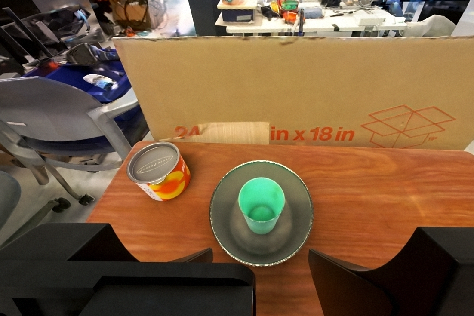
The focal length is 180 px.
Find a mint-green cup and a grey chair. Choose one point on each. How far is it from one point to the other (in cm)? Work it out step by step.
Mint-green cup: at (260, 209), depth ≈ 25.1 cm
Grey chair: at (71, 118), depth ≈ 55.2 cm
Offset across the image ≈ 58.4 cm
Depth offset = 55.2 - 25.1 = 30.1 cm
Straight-line distance = √(offset across the image² + depth offset²) = √(58.4² + 30.1²) = 65.7 cm
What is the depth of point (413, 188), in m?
0.276
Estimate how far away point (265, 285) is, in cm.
20.2
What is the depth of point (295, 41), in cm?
25.6
